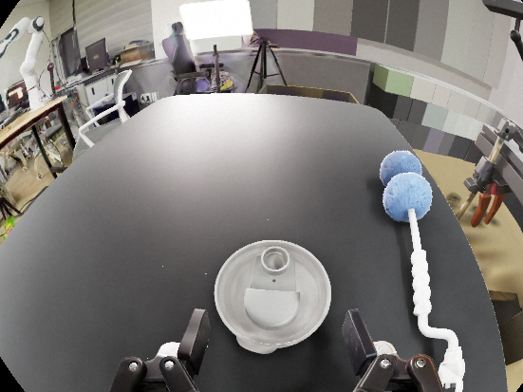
How far do you have to raise or lower the gripper, in its own frame, to point straight at the stick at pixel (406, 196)? No need to be exact. Answer in a sentence.
According to the wrist camera, the stick sits relative to the claw's center line at 5 centimeters up.

How far left or right should I steer the arm to line up with the stick? No need to be exact. Answer in a sentence.
The left/right displacement of the stick relative to the tool tip is 14 centimeters right.

Is the spot at pixel (329, 276) right of the gripper or left of it? Tell me briefly.
The spot at pixel (329, 276) lies to the gripper's right.

how far left or right do the fingers have to go to be in line with the spot at pixel (48, 248)
No need to be exact. Answer in a sentence.
The arm's lateral step to align the jaws with the spot at pixel (48, 248) is 29 centimeters left.

Estimate the gripper-frame move that brings the fingertips to the spot at pixel (281, 129). No need to be exact. Answer in a sentence.
The end effector reaches the spot at pixel (281, 129) with its fingertips after moving 2 centimeters right, 11 centimeters up and 31 centimeters forward.

please estimate depth for the flask lid located at (271, 285)
No need to be exact. Answer in a sentence.
The distance from the camera to the flask lid located at (271, 285) is 16 centimeters.

Question for the scene: gripper goes 6 centimeters ahead in its facing direction — is the spot at pixel (329, 276) still beyond it? (Y/N)
N.

